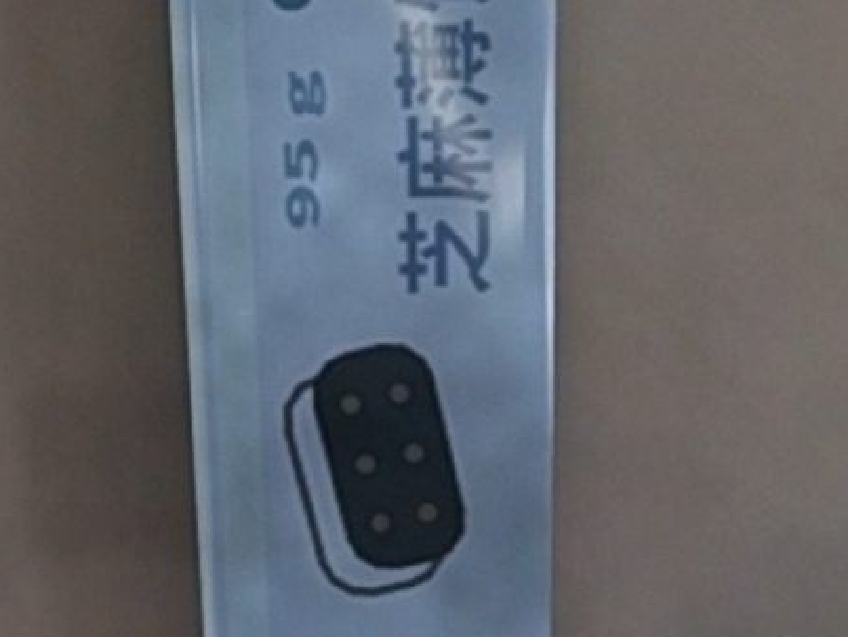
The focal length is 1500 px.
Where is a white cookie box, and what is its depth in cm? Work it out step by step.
Position in the image: (300, 239)
Endpoints: (194, 470), (550, 464)
Apparent size = √((550 - 194)² + (470 - 464)²) = 356 px
True size ≈ 4.3 cm
Depth = focal length × true size / apparent size = 1500 × 4.3 / 356 = 18.1 cm
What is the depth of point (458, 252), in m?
0.176
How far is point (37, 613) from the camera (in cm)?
23.9
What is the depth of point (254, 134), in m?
0.172
